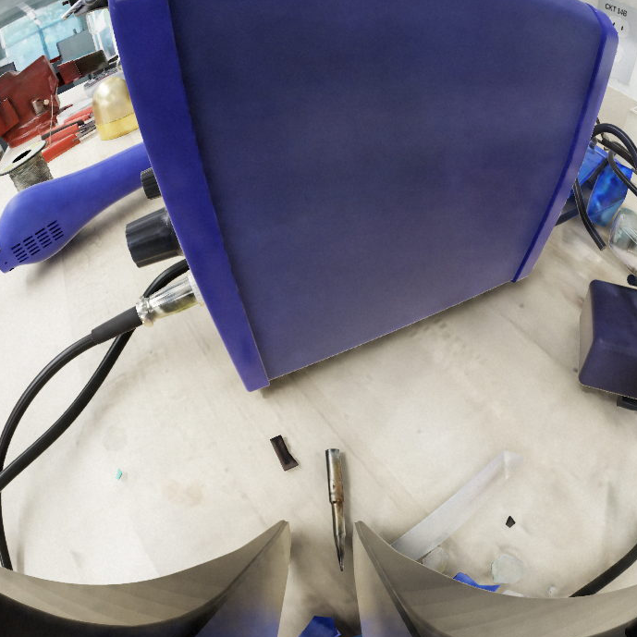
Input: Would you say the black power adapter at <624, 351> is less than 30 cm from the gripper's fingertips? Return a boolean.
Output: True
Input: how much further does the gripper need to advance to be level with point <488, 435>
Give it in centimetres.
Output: 2.9 cm
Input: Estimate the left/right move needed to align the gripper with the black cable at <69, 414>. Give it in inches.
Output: 4.2 in to the left
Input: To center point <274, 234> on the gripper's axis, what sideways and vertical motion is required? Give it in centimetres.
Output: 1.0 cm to the left, 9.0 cm up
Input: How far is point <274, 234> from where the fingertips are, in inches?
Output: 3.6 in
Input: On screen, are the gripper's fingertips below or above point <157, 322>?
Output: Below
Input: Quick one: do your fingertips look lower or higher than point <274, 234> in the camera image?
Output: Lower
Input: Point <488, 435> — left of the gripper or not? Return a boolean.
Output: False
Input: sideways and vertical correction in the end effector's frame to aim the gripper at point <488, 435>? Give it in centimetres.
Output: 6.5 cm to the right, 1.3 cm up
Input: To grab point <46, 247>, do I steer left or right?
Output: Left
